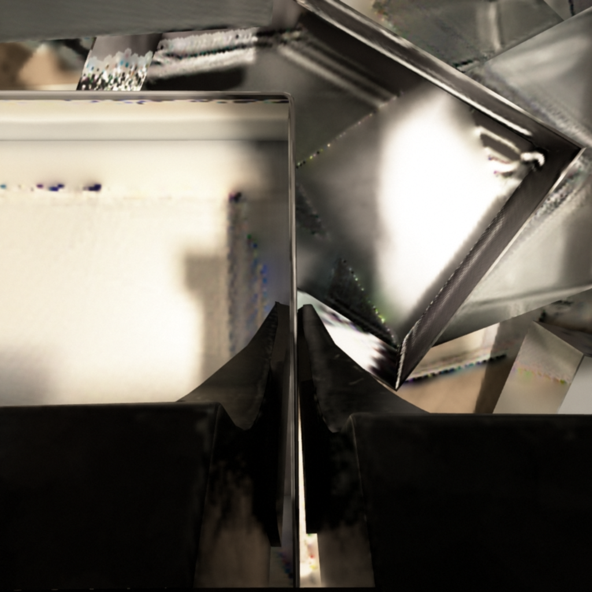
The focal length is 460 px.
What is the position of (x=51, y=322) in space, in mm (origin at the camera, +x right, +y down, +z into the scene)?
(-83, 9, 157)

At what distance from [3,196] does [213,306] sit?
7.7cm

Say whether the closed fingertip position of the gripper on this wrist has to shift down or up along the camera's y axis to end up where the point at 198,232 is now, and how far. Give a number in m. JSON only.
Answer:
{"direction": "up", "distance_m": 0.023}

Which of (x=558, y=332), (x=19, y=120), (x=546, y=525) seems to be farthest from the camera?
(x=558, y=332)

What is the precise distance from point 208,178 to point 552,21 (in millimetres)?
275

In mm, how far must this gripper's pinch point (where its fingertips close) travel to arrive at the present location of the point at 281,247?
22

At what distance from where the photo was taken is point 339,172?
246 mm

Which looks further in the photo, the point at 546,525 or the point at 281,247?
the point at 281,247

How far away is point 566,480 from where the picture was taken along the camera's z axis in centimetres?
3.1

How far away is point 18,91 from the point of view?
0.106 m

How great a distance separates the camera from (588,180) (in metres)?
0.229

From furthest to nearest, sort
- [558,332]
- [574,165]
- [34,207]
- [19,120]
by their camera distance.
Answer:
[558,332], [574,165], [34,207], [19,120]

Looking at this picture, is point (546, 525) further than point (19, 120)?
No

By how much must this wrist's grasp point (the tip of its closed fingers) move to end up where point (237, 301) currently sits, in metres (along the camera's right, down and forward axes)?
(-0.018, 0.000, 0.014)

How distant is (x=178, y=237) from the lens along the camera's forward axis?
0.505ft

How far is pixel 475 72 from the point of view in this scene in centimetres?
22.6

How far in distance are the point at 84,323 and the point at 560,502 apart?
15.5 cm

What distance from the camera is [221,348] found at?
0.521ft

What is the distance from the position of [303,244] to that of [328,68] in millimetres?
91

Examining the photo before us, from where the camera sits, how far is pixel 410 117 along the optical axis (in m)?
0.232

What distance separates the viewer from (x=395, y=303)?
0.850 feet

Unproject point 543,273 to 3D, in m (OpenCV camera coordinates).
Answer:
(0.131, -0.012, 0.244)

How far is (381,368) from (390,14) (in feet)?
0.712

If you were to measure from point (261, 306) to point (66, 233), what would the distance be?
0.069 meters

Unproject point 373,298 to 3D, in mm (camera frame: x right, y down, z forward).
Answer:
(44, 1, 261)

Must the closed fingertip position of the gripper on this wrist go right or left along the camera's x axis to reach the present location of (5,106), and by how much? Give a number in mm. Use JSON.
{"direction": "left", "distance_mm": 68}

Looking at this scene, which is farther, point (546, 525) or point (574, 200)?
point (574, 200)
